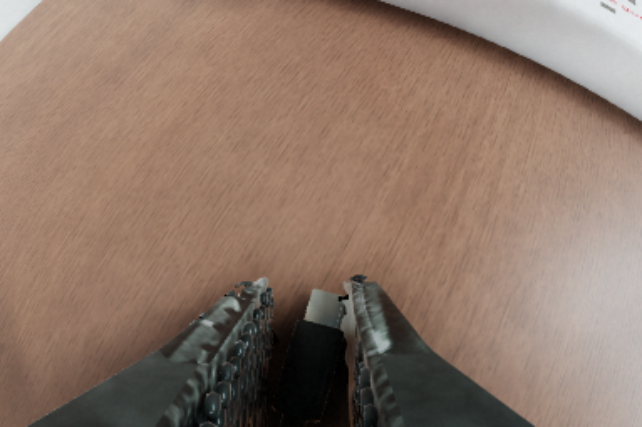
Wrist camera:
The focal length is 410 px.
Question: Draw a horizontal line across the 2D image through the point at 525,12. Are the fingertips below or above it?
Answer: below

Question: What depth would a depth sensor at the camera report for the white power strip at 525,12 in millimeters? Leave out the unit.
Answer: 110

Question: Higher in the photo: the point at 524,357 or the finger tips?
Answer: the finger tips

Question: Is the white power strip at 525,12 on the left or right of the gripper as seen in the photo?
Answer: right

